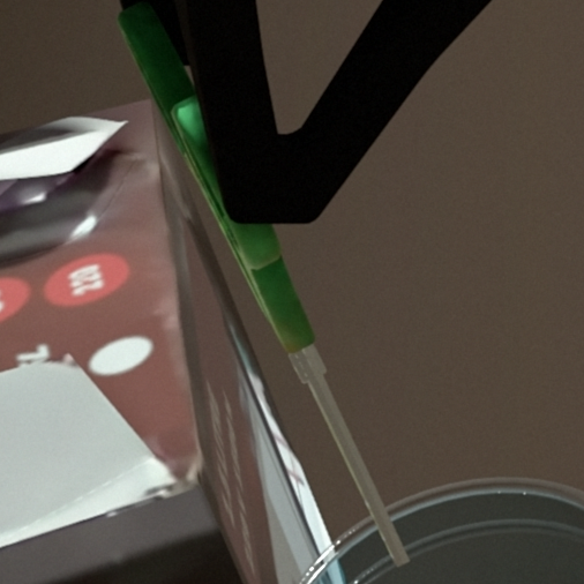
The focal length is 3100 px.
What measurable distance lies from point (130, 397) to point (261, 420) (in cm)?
15.4

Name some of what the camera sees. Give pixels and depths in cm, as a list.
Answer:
- green handled scissors (149,44): 50.5 cm

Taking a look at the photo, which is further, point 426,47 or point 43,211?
point 43,211

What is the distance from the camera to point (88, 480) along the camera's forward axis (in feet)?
2.90

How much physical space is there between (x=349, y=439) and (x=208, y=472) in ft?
1.16

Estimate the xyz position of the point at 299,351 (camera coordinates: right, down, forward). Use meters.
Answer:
(0.001, 0.010, 0.529)

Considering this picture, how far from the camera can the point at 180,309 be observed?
944 millimetres

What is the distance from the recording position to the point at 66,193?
1.01m

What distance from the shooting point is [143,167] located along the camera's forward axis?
3.301ft

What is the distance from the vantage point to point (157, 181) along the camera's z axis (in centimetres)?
99.7

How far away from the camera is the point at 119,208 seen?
992mm

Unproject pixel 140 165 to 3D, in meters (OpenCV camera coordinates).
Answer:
(-0.049, -0.041, 1.008)

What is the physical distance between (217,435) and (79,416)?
59 millimetres

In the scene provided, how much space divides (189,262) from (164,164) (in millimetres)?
36

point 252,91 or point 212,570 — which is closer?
point 252,91

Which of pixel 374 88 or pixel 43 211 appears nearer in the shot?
pixel 374 88

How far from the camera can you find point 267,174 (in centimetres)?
47.5

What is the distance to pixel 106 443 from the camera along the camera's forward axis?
0.89 metres
